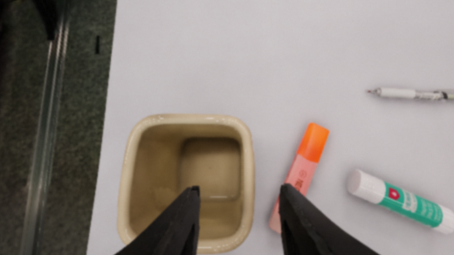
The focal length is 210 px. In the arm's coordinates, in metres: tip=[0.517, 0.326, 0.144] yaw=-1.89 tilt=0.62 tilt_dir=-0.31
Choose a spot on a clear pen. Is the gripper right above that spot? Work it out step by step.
Clear pen: pixel (444, 93)
Spot straight below the gripper: (239, 171)
Error right in the picture ≈ 0.242 m
Error up in the picture ≈ 0.082 m
Picture right, in the arm's axes = (cos(yaw), sin(yaw)) = (cos(-1.89), sin(-1.89)) = (-0.314, -0.949)
Picture up, in the arm's axes = (-sin(yaw), cos(yaw)) = (0.949, -0.314)
Move = error right * picture right + error up * picture up = 0.242 * (-0.314, -0.949) + 0.082 * (0.949, -0.314) = (0.002, -0.255) m
New position = tip + move = (0.517, 0.326) + (0.002, -0.255) = (0.519, 0.071) m
Length of the move = sqrt(0.002^2 + (-0.255)^2) = 0.255 m
Lined up (within 0.02 m)? 0.255 >= 0.02, so no
